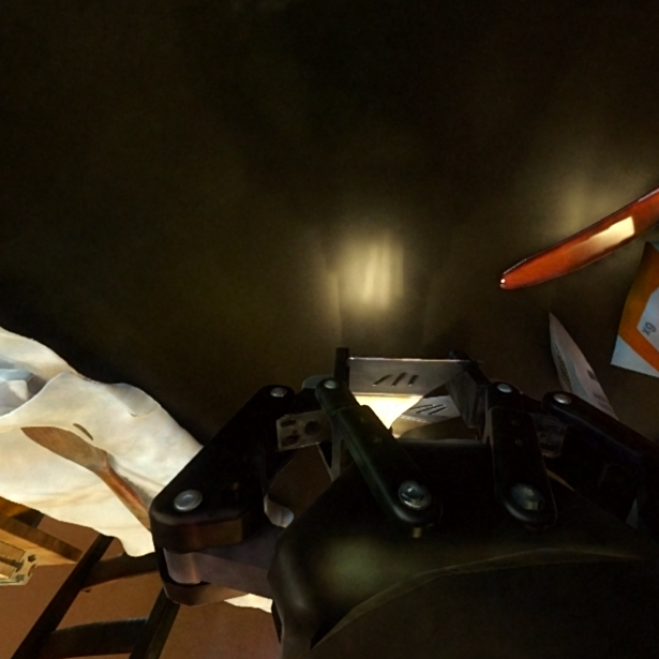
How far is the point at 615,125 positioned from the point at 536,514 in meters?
0.166

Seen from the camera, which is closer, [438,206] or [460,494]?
[460,494]

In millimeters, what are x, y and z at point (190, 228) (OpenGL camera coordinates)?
(-70, 52, -174)

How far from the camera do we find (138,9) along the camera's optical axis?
12.1cm

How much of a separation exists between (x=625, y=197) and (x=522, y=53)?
0.090 m

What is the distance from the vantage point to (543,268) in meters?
0.176

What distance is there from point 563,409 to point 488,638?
0.330ft

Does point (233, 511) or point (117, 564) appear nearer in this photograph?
point (233, 511)

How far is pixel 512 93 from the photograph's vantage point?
129 millimetres

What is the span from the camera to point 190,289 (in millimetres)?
199

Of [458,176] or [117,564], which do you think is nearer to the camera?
[458,176]

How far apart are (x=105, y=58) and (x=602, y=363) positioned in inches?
13.08

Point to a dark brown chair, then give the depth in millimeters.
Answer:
(114, 634), 638 millimeters

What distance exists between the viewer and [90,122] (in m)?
0.145

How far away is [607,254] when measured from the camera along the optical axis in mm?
169

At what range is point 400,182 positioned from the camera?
0.504 feet

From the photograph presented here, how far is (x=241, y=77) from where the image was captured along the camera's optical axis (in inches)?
5.18

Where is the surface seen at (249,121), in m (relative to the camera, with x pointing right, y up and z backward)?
(-0.033, 0.088, -0.141)

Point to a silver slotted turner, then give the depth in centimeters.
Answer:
(384, 393), 21.5 centimeters
